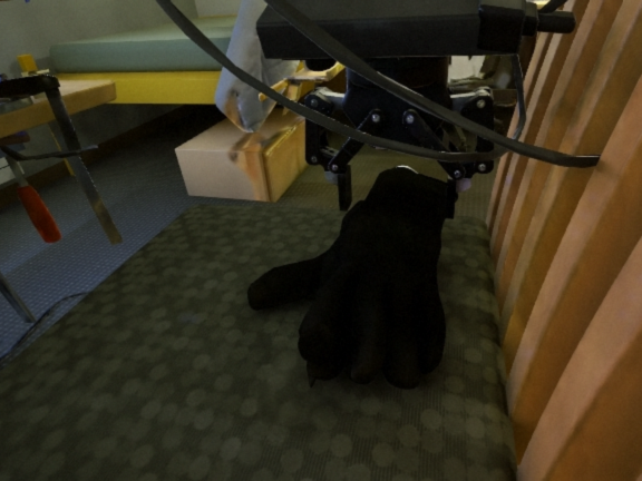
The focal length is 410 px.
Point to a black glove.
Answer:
(365, 331)

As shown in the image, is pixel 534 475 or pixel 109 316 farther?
pixel 109 316

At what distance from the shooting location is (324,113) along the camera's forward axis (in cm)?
32.2

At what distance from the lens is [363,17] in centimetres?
19.9

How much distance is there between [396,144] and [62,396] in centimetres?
30.3

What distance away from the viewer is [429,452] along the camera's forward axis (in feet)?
0.80

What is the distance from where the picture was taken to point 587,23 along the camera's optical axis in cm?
24.9

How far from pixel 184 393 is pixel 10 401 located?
0.436 feet

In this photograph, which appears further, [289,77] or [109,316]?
[289,77]

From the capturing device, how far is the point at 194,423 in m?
0.28

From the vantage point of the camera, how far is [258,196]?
2.15m

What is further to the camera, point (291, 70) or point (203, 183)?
point (203, 183)

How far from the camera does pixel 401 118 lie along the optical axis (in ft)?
1.01

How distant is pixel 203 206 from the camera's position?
1.893 feet

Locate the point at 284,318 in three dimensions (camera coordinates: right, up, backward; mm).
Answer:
(-31, -68, -358)

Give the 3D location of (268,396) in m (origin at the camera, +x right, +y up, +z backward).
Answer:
(-0.037, -0.110, -0.292)

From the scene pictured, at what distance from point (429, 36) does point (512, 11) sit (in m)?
0.04

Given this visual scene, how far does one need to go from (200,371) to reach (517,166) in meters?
0.32
